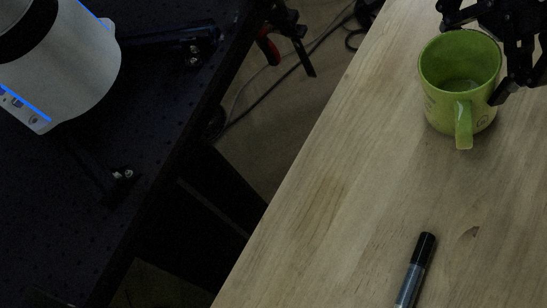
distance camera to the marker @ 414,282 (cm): 52
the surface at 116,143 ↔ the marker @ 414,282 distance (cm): 42
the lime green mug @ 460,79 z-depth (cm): 62
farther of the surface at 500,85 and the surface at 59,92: surface at 59,92
